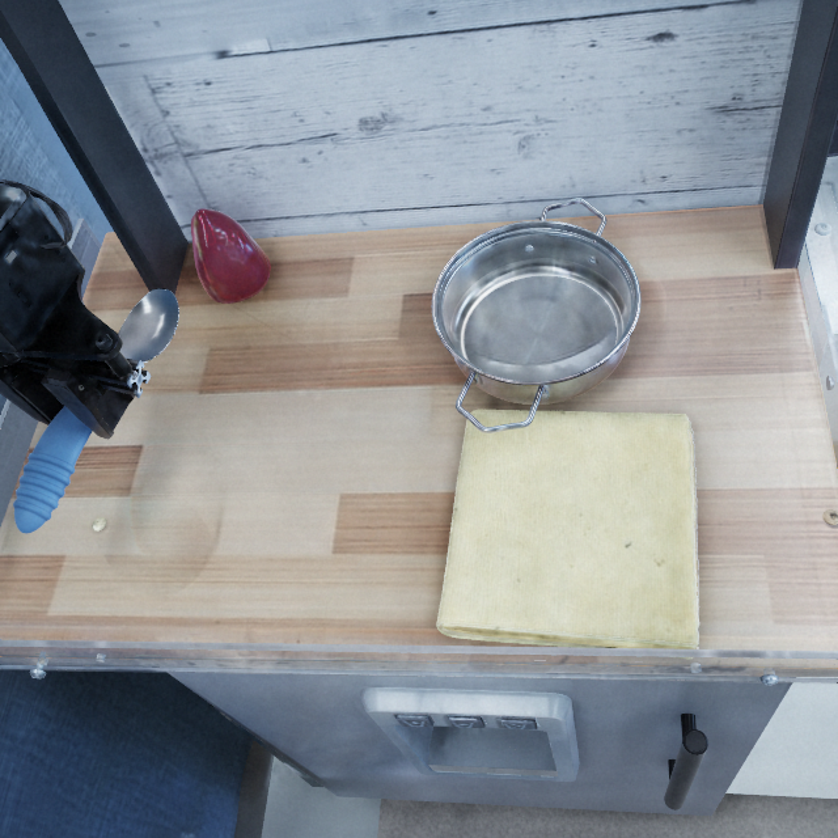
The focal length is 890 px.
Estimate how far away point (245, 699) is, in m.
0.53
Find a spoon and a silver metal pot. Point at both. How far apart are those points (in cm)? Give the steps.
Spoon: pixel (38, 486), depth ≈ 37.5 cm
Silver metal pot: pixel (502, 327), depth ≈ 44.7 cm
Gap in the image plane ≈ 21.6 cm
Depth gap = 44.7 − 37.5 = 7.2 cm
Straight-line distance = √(gap in the image plane² + depth gap²) = √(21.6² + 7.2²) = 22.8 cm
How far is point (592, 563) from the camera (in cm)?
36.5
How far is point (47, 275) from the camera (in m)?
0.34
